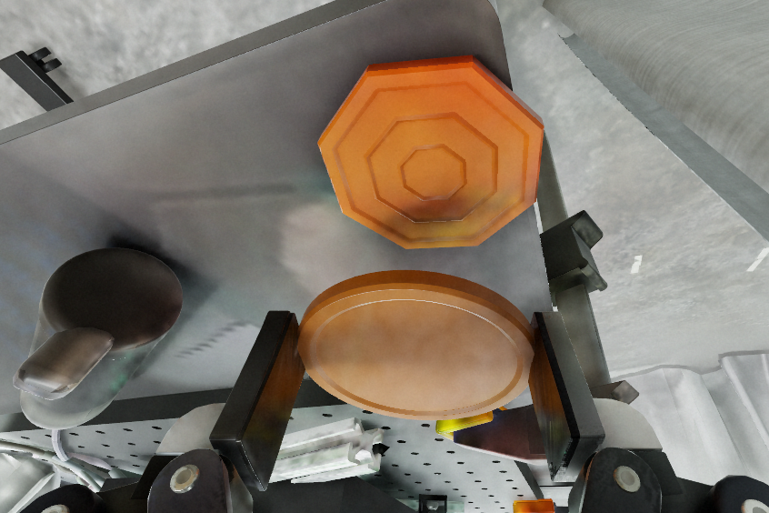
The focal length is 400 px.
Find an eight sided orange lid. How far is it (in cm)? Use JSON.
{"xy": [474, 170], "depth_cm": 11.7}
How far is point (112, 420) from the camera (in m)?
0.259
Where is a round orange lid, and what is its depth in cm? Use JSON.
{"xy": [459, 369], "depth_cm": 11.4}
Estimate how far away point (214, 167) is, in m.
0.127
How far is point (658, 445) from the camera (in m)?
0.080
